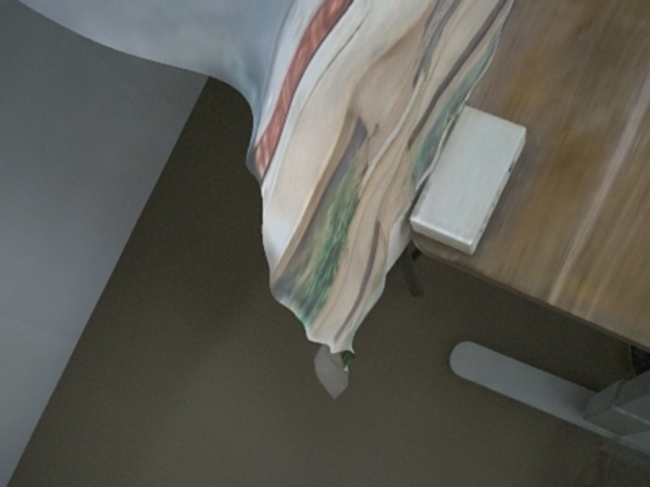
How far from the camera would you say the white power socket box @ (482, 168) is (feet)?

3.0

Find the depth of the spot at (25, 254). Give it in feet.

5.3

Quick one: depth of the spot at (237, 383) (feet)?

6.0

